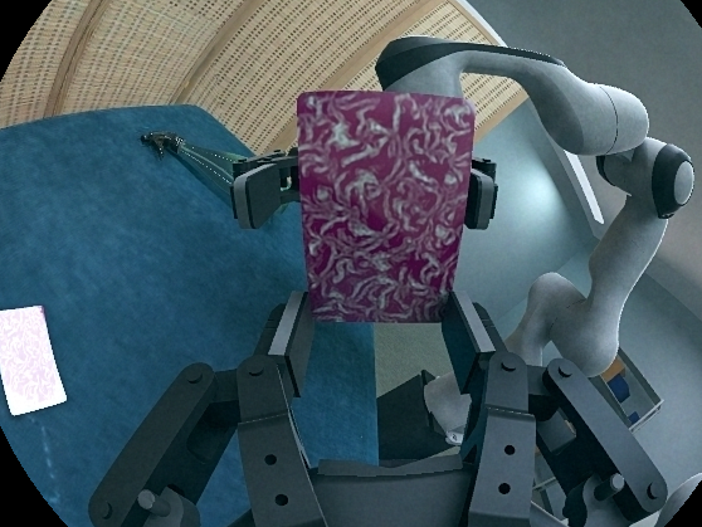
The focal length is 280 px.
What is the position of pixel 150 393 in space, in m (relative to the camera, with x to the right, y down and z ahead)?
(-0.181, 0.117, 0.187)

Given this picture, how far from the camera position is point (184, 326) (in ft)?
0.865

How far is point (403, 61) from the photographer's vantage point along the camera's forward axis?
0.237 metres

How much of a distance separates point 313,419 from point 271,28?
3.777 feet

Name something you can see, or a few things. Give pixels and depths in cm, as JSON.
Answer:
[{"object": "green bottle", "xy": [218, 161], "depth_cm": 44.4}, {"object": "pink patterned rectangle", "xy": [371, 155], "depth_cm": 8.4}]

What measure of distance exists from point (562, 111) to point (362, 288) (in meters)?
0.349

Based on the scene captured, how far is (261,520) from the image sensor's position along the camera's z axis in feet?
0.106

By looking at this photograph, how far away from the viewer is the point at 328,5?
0.722 meters

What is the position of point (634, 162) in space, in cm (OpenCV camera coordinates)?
(43.5, -15.2, 24.6)

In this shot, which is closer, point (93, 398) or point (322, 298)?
point (322, 298)

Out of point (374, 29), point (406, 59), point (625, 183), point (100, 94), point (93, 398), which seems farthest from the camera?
point (374, 29)

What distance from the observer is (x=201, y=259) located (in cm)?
34.7

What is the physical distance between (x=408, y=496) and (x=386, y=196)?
0.276 ft

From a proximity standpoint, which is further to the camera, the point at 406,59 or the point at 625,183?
the point at 625,183

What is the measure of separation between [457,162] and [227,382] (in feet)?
0.327

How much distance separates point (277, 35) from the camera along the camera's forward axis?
761mm

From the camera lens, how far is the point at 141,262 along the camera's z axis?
263 millimetres

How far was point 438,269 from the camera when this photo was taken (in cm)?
10.2
